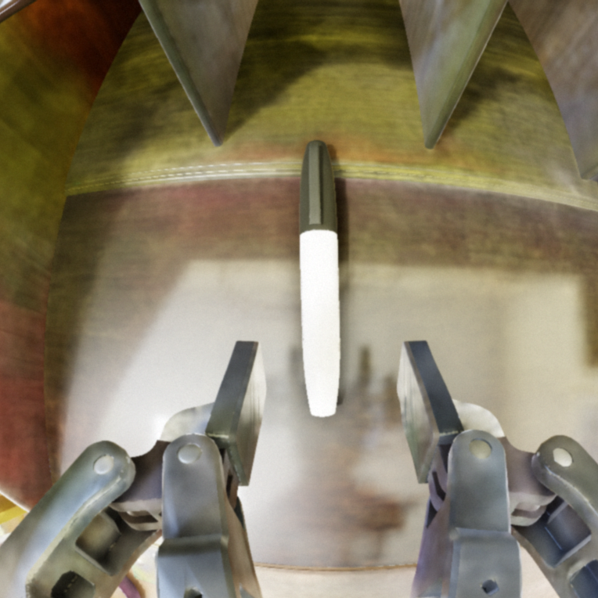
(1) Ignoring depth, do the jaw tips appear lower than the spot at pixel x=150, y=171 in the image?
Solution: Yes.
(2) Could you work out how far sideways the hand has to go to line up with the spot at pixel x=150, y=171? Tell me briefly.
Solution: That's 4.2 in to the left.
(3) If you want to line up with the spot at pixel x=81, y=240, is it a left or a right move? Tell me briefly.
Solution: For the spot at pixel x=81, y=240, it's left.
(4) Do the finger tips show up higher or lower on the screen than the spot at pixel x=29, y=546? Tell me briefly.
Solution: The finger tips are higher in the photo.
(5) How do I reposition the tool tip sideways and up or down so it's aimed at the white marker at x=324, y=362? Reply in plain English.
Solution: 0.1 in to the left and 1.1 in down, then it's aligned.
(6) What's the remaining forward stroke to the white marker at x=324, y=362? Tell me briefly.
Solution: 1.3 in from the fingertips.
